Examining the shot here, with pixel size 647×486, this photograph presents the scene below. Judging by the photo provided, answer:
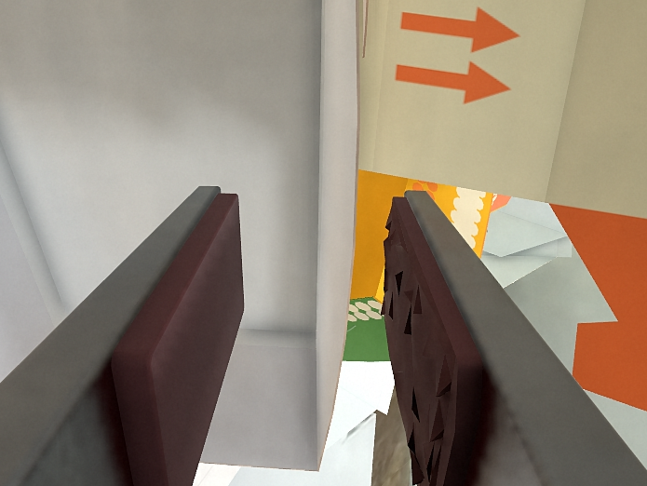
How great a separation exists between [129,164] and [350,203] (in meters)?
0.089

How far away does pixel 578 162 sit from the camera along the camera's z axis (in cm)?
12.4

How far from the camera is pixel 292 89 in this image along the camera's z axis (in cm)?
13.9

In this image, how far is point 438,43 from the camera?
0.410ft

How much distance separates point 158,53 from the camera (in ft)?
0.450

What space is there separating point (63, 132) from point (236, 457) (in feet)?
0.378

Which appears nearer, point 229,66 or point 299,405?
point 229,66

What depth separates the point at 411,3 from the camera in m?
0.124

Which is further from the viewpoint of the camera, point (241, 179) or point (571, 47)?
point (241, 179)

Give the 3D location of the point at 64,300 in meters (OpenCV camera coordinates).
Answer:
(-0.103, 0.023, 0.197)

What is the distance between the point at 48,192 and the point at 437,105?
5.12 inches

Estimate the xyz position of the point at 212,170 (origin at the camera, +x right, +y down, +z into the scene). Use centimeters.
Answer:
(-3.5, -2.3, 15.6)

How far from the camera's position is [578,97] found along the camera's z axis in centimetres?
12.1

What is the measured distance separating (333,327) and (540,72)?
8.4 cm

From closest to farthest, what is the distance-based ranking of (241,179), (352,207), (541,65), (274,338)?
(352,207)
(541,65)
(241,179)
(274,338)

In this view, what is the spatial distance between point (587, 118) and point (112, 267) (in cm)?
16.2

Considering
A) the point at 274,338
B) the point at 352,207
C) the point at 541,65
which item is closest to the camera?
the point at 352,207

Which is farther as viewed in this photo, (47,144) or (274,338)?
(274,338)

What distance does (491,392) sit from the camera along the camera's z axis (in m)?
0.036

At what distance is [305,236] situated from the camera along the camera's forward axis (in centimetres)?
16.7

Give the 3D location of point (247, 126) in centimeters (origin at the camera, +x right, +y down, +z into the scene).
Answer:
(-2.3, -3.5, 14.7)

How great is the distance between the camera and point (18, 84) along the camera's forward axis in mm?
147

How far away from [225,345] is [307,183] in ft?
0.305
